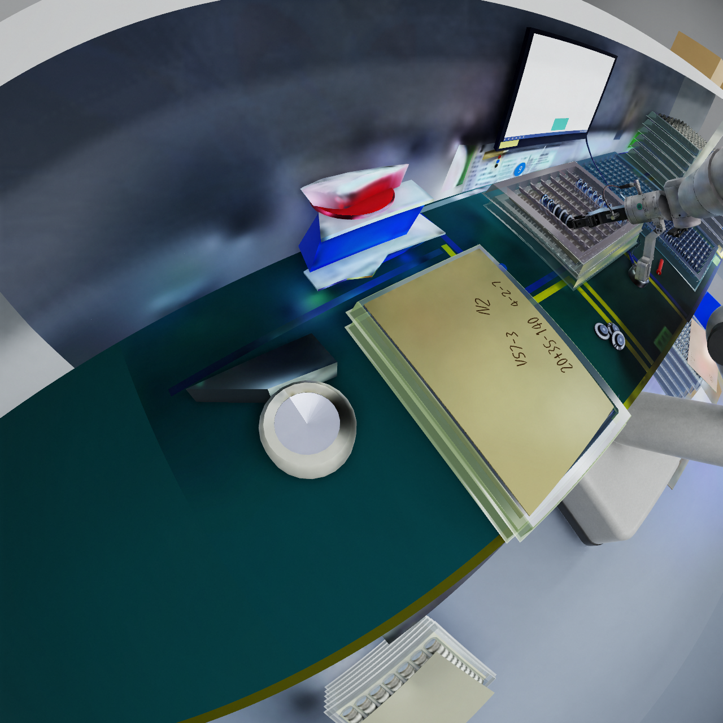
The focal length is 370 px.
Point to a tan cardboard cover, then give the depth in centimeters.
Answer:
(522, 402), 46.7 centimeters

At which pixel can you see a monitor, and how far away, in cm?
(561, 64), 54.8 cm

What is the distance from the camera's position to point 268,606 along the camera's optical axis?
397 mm

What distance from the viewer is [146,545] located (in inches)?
16.29

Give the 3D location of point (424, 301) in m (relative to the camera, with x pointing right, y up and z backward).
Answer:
(0.091, 0.087, -0.531)

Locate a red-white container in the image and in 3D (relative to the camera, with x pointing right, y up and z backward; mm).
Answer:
(322, 191), at (-58, 252, -515)

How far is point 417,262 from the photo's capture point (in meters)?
0.680

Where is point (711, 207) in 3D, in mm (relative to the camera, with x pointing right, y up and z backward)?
(462, 204, -307)

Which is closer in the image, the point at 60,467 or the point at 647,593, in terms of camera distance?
the point at 60,467

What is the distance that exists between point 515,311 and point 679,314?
59.9 cm

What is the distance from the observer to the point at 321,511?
0.464 m

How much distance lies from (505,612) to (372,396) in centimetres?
104.4

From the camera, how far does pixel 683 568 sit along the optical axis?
105.2 centimetres

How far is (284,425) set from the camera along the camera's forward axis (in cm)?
46.7

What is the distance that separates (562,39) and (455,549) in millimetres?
963

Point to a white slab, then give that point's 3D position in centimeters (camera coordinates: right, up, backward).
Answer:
[323,275], at (-6.0, 13.4, -57.3)

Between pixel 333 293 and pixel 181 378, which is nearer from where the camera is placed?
pixel 181 378

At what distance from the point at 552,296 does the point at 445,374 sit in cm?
36.8

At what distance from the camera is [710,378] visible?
1180 mm

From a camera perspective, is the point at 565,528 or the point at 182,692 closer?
the point at 182,692

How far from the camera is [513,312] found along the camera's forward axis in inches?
21.14
